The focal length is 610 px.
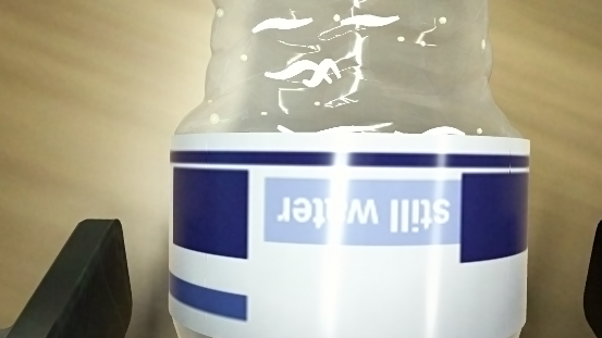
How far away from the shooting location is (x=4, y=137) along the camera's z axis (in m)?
0.15

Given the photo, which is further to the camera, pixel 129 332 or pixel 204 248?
pixel 129 332

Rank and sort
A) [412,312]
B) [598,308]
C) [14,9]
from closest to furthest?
[412,312] < [598,308] < [14,9]

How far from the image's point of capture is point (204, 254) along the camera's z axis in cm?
9.7

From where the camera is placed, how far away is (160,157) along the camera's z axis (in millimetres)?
155

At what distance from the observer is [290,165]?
89mm

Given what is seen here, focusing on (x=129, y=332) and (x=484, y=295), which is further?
(x=129, y=332)

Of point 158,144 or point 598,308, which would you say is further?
point 158,144

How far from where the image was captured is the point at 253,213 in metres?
0.09

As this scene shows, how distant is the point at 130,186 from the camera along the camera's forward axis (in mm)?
155

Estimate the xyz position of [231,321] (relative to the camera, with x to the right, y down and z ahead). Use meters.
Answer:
(-0.011, 0.023, 0.093)

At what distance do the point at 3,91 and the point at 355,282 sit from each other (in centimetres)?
11.2

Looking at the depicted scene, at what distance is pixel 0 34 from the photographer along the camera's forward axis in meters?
0.15

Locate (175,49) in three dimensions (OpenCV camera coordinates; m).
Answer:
(-0.032, -0.030, 0.155)

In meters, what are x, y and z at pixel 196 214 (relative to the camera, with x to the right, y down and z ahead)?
(-0.017, 0.007, 0.099)

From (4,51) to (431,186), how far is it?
11.8 cm

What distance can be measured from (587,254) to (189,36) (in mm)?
115

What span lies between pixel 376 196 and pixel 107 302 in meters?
0.05

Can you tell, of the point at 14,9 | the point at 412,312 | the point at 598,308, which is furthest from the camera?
the point at 14,9

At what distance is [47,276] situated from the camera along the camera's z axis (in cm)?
9.1

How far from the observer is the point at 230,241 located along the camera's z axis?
93 mm
